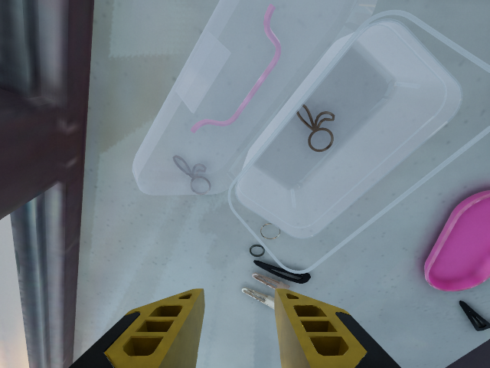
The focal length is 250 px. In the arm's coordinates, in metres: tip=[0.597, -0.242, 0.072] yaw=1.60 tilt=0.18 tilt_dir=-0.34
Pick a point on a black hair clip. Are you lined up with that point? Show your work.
Black hair clip: at (465, 307)
Going straight down, the gripper lands at: (249, 188)
Offset right in the picture ≈ 0.249 m
Offset up in the picture ≈ -0.146 m
Picture right, in the arm's axes = (cos(yaw), sin(yaw)) = (cos(1.60), sin(1.60)) = (-0.029, 1.000)
Picture up, in the arm's axes = (-sin(yaw), cos(yaw)) = (-1.000, -0.029)
Move = offset right * picture right + offset up * picture up = 0.249 * (-0.029, 1.000) + (-0.146) * (-1.000, -0.029) = (0.139, 0.253) m
New position = tip + move = (0.597, -0.242) + (0.139, 0.253) = (0.736, 0.011) m
Distance to move = sqrt(0.139^2 + 0.253^2) = 0.289 m
Lined up (within 0.02 m)? 0.289 >= 0.02, so no
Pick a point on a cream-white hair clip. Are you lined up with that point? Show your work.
Cream-white hair clip: at (266, 297)
Going straight down, the gripper lands at: (249, 188)
Offset right in the picture ≈ 0.022 m
Offset up in the picture ≈ -0.145 m
Picture right, in the arm's axes = (cos(yaw), sin(yaw)) = (cos(1.60), sin(1.60)) = (-0.029, 1.000)
Picture up, in the arm's axes = (-sin(yaw), cos(yaw)) = (-1.000, -0.029)
Move = offset right * picture right + offset up * picture up = 0.022 * (-0.029, 1.000) + (-0.145) * (-1.000, -0.029) = (0.144, 0.026) m
New position = tip + move = (0.597, -0.242) + (0.144, 0.026) = (0.741, -0.216) m
Distance to move = sqrt(0.144^2 + 0.026^2) = 0.146 m
Lined up (within 0.02 m)? 0.146 >= 0.02, so no
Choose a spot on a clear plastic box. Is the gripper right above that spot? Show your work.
Clear plastic box: at (256, 64)
Going straight down, the gripper lands at: (249, 188)
Offset right in the picture ≈ 0.005 m
Offset up in the picture ≈ 0.109 m
Picture right, in the arm's axes = (cos(yaw), sin(yaw)) = (cos(1.60), sin(1.60)) = (-0.029, 1.000)
Picture up, in the arm's axes = (-sin(yaw), cos(yaw)) = (-1.000, -0.029)
Move = offset right * picture right + offset up * picture up = 0.005 * (-0.029, 1.000) + 0.109 * (-1.000, -0.029) = (-0.109, 0.002) m
New position = tip + move = (0.597, -0.242) + (-0.109, 0.002) = (0.488, -0.240) m
Distance to move = sqrt((-0.109)^2 + 0.002^2) = 0.109 m
Lined up (within 0.02 m)? 0.109 >= 0.02, so no
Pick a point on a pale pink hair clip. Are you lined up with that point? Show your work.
Pale pink hair clip: at (279, 284)
Going straight down, the gripper lands at: (249, 188)
Offset right in the picture ≈ 0.035 m
Offset up in the picture ≈ -0.120 m
Picture right, in the arm's axes = (cos(yaw), sin(yaw)) = (cos(1.60), sin(1.60)) = (-0.029, 1.000)
Picture up, in the arm's axes = (-sin(yaw), cos(yaw)) = (-1.000, -0.029)
Move = offset right * picture right + offset up * picture up = 0.035 * (-0.029, 1.000) + (-0.120) * (-1.000, -0.029) = (0.119, 0.038) m
New position = tip + move = (0.597, -0.242) + (0.119, 0.038) = (0.716, -0.204) m
Distance to move = sqrt(0.119^2 + 0.038^2) = 0.125 m
Lined up (within 0.02 m)? 0.125 >= 0.02, so no
